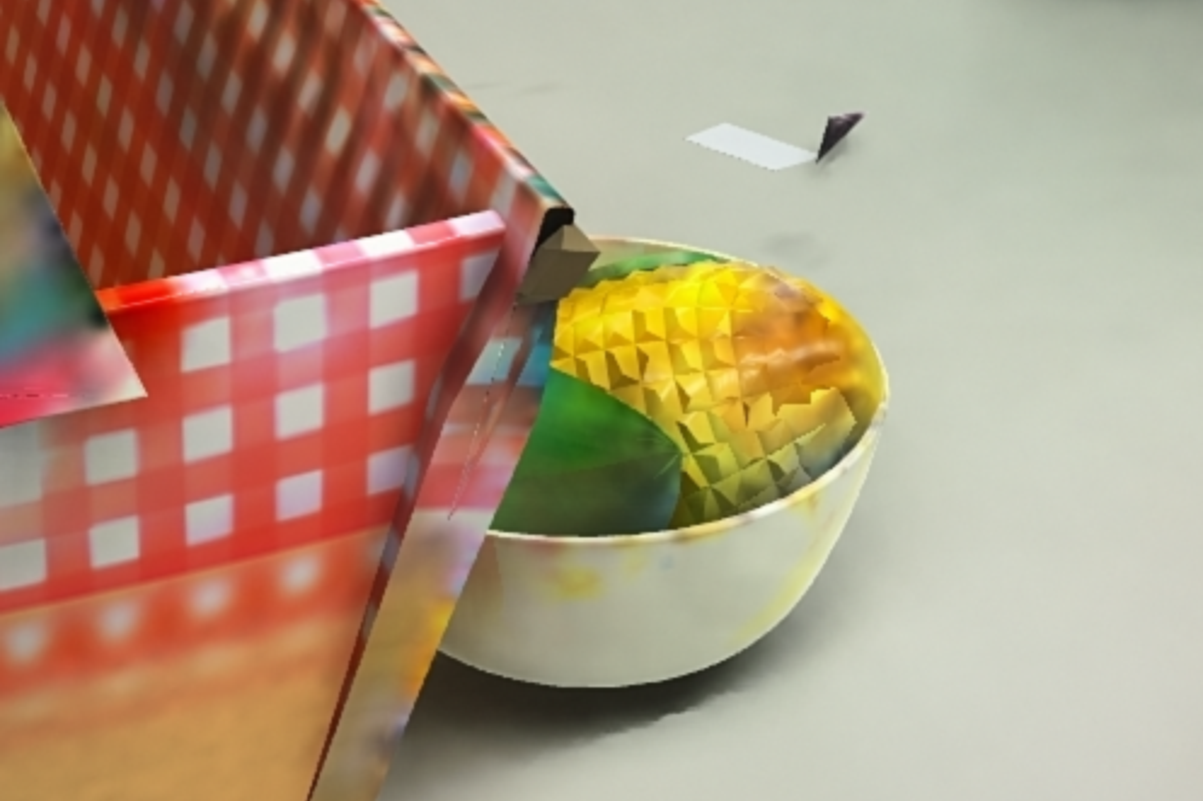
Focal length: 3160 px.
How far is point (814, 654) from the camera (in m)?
0.44
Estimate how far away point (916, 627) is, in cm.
44.5
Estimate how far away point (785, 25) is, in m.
0.62
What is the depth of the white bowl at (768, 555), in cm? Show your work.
Actual size ≈ 5.8 cm
Edge pixels: (462, 661), (866, 475)
Size in the image = √((866 − 462)² + (661 − 475)²) = 445 px
Depth = focal length × actual size / size in the image = 3160 × 5.8 / 445 = 41.2 cm
